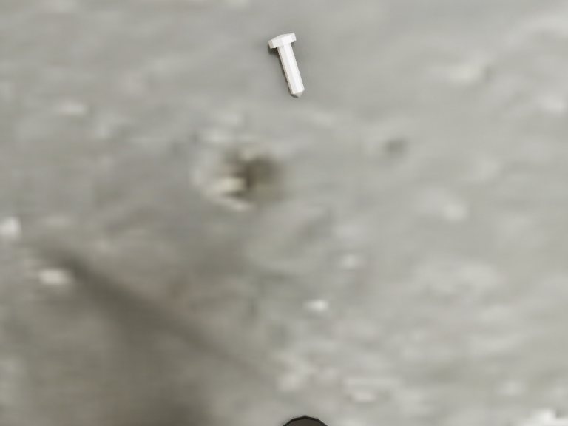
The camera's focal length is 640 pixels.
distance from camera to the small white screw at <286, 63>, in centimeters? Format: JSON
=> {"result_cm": 10.9}
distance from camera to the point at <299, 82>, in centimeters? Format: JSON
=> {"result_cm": 11.0}
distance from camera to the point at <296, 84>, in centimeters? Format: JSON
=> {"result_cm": 11.0}
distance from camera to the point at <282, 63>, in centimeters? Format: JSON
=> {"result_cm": 11.0}
